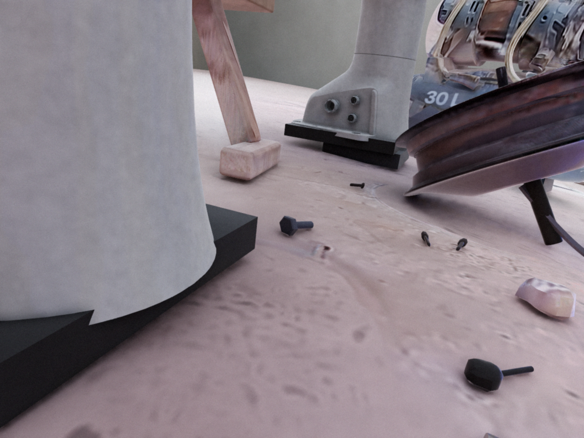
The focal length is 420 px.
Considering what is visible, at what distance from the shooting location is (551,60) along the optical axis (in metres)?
0.841

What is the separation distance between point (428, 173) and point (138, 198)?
0.372 meters

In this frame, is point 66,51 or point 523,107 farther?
point 523,107

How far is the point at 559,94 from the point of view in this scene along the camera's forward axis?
377 millimetres

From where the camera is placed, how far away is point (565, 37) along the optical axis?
0.805 m

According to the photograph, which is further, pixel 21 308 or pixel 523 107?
pixel 523 107

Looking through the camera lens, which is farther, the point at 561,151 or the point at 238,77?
the point at 238,77

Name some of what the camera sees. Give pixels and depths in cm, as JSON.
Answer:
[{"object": "dark grey bolt", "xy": [285, 226], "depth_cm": 31.0}, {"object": "small black hardware", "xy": [482, 375], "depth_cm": 17.8}, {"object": "cable", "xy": [574, 243], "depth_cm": 45.6}, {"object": "wooden stool", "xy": [243, 131], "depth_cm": 50.0}]

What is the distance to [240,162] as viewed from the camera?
1.409ft

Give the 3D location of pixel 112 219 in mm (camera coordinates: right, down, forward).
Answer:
(-62, 0, 144)

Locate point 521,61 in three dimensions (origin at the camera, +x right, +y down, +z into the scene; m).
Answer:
(0.477, -0.327, 0.878)

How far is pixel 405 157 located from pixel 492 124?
40.4cm

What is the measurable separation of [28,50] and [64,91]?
0.014 metres

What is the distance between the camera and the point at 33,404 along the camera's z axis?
12.9 centimetres

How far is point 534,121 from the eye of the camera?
386 mm

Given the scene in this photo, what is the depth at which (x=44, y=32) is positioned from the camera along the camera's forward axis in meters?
0.122

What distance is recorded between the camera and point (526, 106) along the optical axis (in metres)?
0.387

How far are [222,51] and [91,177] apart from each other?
393mm
